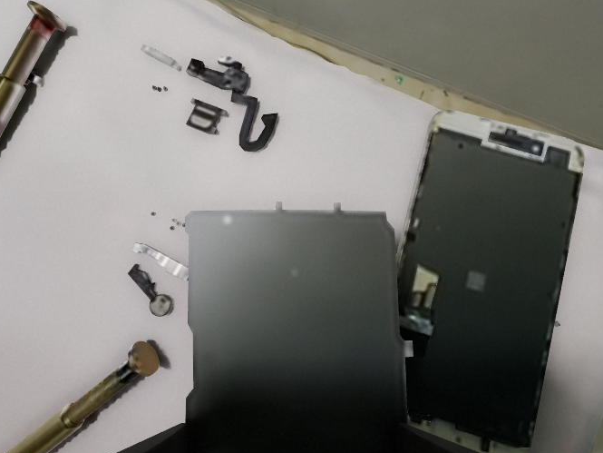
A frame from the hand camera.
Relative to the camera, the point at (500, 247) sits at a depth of 13.9 cm.
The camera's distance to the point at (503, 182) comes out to 14.1 cm.
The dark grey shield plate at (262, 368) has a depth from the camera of 8.7 cm.
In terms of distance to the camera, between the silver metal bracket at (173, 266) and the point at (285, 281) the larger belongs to the silver metal bracket at (173, 266).
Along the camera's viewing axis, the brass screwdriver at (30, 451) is 10.7 cm out.
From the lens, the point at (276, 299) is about 8.8 cm away.
